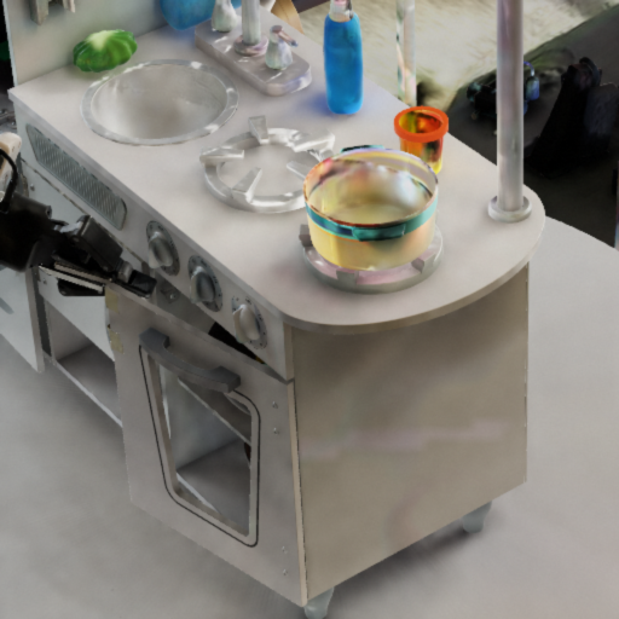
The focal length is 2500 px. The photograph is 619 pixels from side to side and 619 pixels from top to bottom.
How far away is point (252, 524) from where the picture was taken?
2.54 meters

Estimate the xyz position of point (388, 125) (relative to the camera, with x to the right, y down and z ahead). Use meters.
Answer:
(0.081, -0.189, 2.552)

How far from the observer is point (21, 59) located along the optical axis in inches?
103.55

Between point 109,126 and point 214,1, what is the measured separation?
181 millimetres

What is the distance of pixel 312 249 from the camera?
2367 millimetres

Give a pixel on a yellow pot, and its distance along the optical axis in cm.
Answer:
(357, 204), 239.1 cm

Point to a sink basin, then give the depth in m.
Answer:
[187,88], 2.667 m

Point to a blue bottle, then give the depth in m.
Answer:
(346,65), 2.529 m

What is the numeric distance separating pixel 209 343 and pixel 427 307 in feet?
0.79

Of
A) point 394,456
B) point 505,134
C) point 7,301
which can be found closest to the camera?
point 505,134

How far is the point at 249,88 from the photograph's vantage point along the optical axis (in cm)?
261.8

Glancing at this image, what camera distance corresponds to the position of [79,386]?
2.84 m

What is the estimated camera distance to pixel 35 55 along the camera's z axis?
8.657ft

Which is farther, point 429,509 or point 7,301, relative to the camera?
point 7,301

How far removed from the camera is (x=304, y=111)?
2.58 m

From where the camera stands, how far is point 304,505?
2.48 metres

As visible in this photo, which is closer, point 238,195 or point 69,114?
point 238,195

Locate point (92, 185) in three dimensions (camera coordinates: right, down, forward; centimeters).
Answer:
(-22.3, -12.7, 256.2)

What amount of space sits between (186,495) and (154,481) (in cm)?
4.2

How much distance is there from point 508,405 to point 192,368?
0.36 metres
